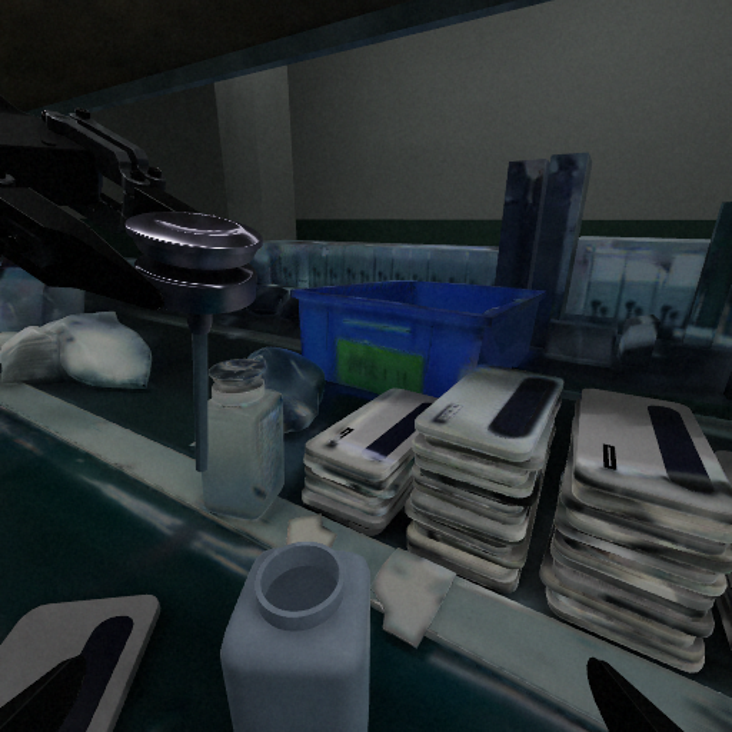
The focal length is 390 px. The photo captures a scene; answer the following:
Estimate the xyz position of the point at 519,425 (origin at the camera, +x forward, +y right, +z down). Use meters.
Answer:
(0.274, 0.107, 0.041)

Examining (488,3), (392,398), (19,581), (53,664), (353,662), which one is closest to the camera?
(353,662)

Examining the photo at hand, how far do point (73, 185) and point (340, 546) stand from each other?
0.869 feet

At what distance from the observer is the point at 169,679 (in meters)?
0.21

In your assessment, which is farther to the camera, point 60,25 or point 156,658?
point 60,25

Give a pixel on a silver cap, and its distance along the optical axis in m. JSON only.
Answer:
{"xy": [173, 248], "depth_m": 0.115}

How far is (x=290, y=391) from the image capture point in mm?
446

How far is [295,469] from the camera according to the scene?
1.287 feet

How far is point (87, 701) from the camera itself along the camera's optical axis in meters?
0.20

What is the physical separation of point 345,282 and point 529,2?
3.318ft

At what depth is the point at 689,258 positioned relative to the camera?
0.84m

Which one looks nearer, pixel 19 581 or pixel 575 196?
pixel 19 581

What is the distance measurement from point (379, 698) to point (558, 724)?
89 mm

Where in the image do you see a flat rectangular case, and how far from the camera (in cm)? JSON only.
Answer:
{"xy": [429, 505], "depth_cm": 27.4}

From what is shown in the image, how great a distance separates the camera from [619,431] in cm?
28.4

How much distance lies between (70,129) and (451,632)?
1.039 ft

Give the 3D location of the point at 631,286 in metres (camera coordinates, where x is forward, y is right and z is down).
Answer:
(0.912, 0.617, -0.184)

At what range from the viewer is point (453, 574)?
264 millimetres

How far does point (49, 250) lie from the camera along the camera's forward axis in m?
0.12
